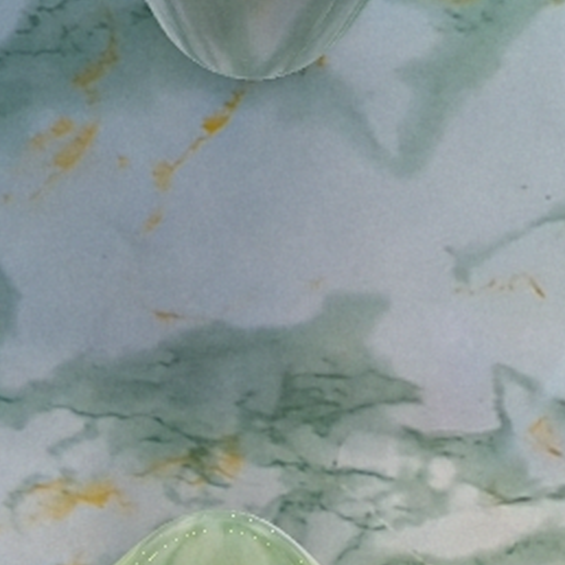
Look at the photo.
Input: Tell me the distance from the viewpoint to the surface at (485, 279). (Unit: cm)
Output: approx. 16.9 cm
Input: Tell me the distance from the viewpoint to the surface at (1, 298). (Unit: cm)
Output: approx. 15.7 cm
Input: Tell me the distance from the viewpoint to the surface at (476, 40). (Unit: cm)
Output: approx. 17.6 cm
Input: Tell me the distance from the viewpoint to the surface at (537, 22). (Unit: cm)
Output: approx. 17.7 cm
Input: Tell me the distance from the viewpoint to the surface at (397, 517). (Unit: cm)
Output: approx. 15.9 cm
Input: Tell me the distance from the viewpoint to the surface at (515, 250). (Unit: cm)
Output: approx. 17.0 cm
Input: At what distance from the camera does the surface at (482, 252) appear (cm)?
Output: approx. 17.0 cm
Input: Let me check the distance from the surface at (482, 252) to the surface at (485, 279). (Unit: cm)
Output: approx. 0.7 cm
